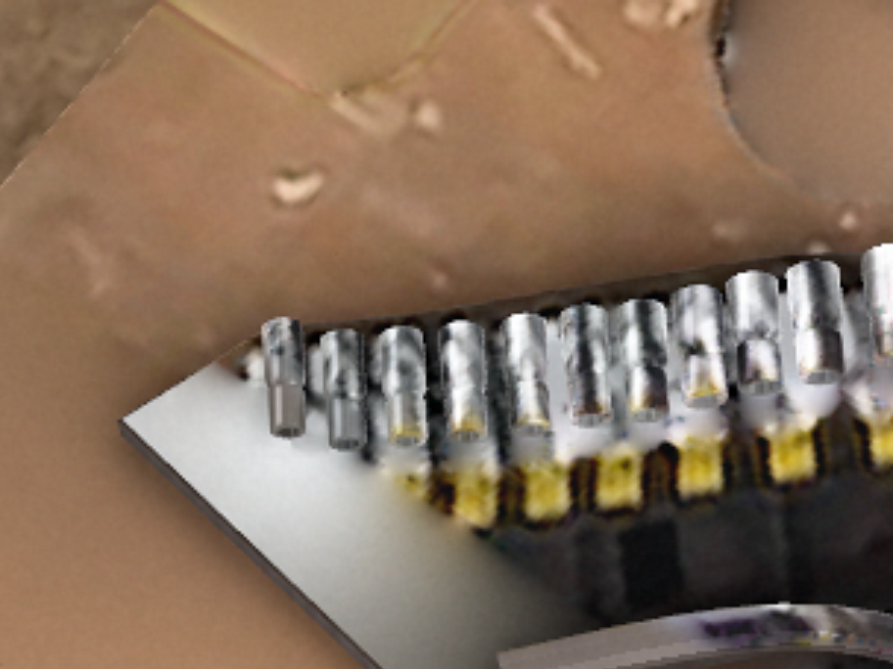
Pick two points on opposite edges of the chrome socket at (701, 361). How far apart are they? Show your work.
True span ≈ 3.6 cm
Edges: (695, 285), (705, 410)
Span in the image = sqrt((705 - 695)^2 + (410 - 285)^2) = 125 px
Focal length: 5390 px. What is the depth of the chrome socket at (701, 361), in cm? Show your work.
Distance from the camera = focal length * true span / span in the image = 5390 * 3.6 / 125 = 155.2 cm
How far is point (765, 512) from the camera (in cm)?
153.7
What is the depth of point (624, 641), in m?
1.506
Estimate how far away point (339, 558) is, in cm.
152.9
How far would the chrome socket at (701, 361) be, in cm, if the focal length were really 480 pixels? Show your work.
Distance from the camera = focal length * true span / span in the image = 480 * 3.6 / 125 = 13.8 cm
